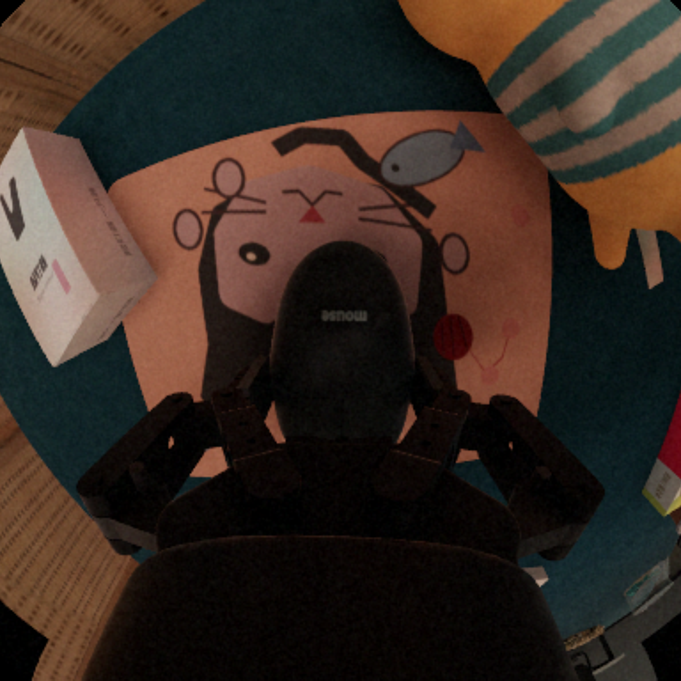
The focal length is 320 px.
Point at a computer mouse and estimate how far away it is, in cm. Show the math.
Location: (330, 300)
Edges: (271, 338), (413, 343)
Size in pixels = √((413 - 271)² + (343 - 338)²) = 142 px
Real size ≈ 5.9 cm
Depth = focal length × real size / size in pixels = 320 × 5.9 / 142 = 13.3 cm
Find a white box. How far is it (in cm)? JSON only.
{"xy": [38, 238], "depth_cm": 10.2}
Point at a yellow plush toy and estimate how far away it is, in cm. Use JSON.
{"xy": [577, 78], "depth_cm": 5.1}
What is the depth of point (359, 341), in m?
0.121
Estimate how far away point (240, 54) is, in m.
0.124
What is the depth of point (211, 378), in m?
0.180
